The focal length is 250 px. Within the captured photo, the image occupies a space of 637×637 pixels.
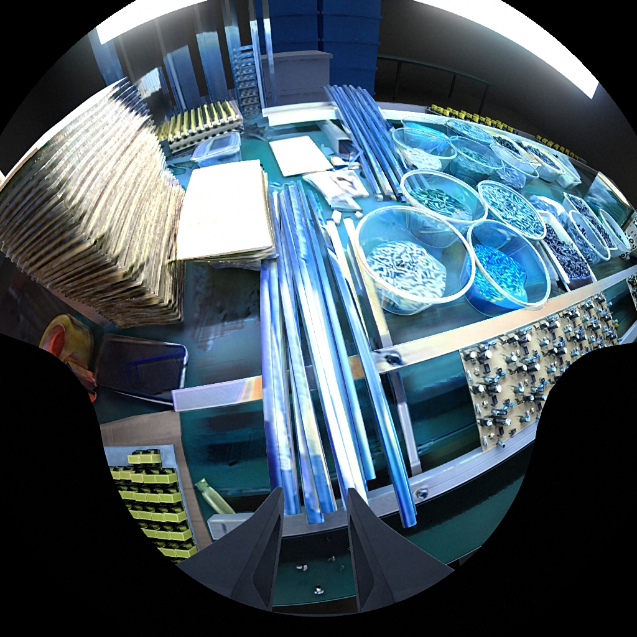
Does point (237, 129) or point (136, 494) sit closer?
point (136, 494)

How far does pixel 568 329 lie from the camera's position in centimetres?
21.9

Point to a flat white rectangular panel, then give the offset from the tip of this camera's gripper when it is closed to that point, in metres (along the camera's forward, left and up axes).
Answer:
(290, 150), offset (0.398, 0.065, 0.489)

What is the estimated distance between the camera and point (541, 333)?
22.7 cm

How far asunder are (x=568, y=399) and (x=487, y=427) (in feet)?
0.853

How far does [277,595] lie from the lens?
0.163m

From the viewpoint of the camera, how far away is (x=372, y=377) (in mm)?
191

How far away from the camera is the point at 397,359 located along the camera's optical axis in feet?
0.701

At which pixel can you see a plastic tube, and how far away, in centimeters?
(339, 277), 26.5 centimeters

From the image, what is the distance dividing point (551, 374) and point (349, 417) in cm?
26.4

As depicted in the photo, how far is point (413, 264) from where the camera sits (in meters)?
0.322

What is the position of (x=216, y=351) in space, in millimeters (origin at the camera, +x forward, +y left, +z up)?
(300, 128, -42)

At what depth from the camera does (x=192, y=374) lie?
28.7 cm

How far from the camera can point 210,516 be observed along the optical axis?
0.689 feet

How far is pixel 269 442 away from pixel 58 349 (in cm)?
41.8

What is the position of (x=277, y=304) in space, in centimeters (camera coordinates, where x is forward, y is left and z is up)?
(24.7, 4.0, 1.4)

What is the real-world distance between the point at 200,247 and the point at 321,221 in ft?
0.560

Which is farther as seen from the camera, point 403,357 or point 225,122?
point 225,122
